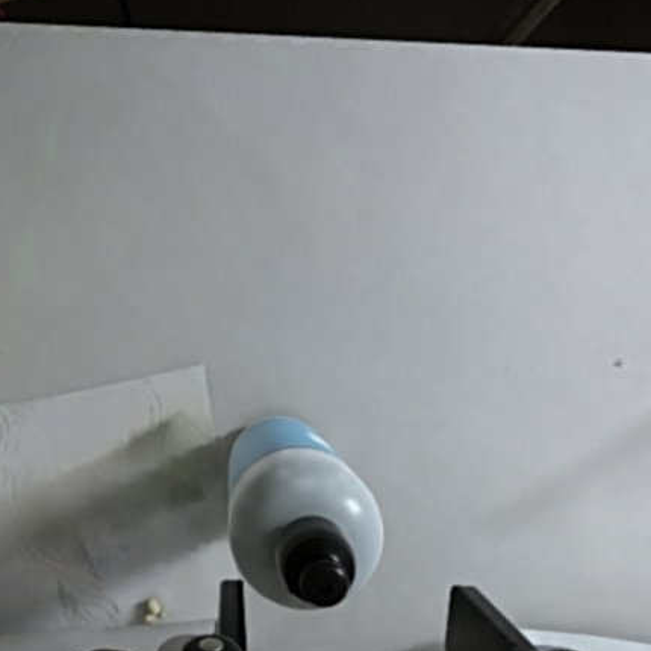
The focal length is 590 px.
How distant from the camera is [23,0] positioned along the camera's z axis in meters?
1.08

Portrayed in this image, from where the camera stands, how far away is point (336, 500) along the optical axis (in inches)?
8.60

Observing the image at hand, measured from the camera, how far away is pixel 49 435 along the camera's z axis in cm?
35.9

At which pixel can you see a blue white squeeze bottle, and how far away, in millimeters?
[265,470], 232 millimeters

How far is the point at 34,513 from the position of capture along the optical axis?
353 mm

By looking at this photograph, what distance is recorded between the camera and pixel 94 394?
36.7 cm

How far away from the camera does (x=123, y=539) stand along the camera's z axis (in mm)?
364
